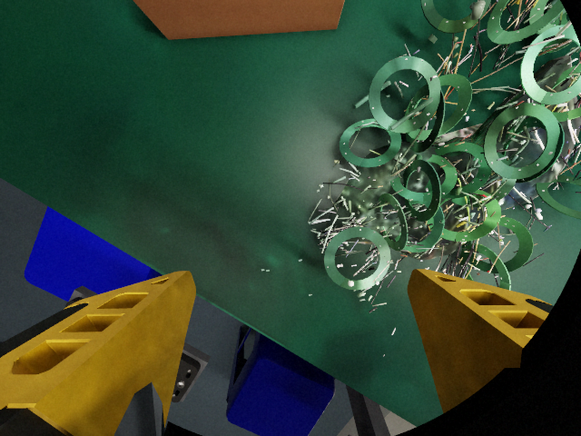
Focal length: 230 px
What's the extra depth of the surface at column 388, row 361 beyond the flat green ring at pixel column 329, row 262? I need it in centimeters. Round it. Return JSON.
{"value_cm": 10}
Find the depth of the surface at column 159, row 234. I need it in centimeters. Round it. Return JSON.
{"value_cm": 31}
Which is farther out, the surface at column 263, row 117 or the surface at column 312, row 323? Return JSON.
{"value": "surface at column 312, row 323"}
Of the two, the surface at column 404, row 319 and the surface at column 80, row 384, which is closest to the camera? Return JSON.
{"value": "surface at column 80, row 384"}
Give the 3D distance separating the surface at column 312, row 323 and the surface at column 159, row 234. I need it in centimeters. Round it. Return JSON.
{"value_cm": 25}
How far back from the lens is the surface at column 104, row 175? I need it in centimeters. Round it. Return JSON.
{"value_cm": 29}
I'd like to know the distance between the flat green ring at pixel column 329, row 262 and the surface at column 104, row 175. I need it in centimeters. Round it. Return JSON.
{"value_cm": 31}
